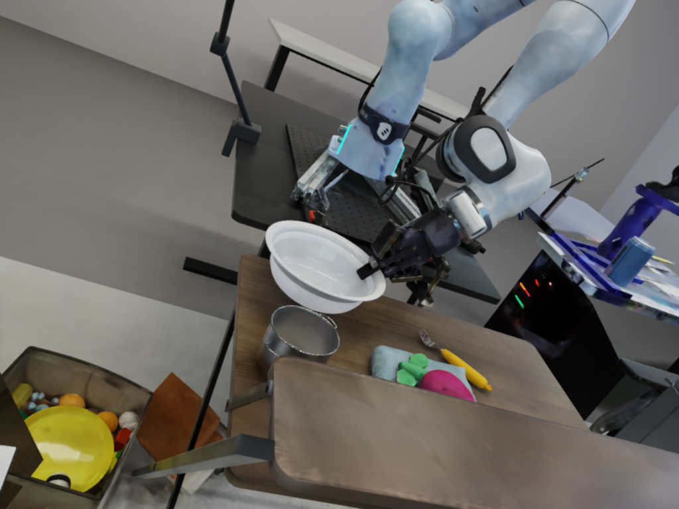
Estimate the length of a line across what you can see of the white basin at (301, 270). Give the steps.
Physical size ≈ 18.8 cm
Edge pixels: (266, 242), (376, 298)
Size in pixels = √((376 - 266)² + (298 - 242)²) = 123 px
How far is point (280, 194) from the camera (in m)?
1.113
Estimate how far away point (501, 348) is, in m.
1.027
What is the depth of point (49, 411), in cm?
104.8
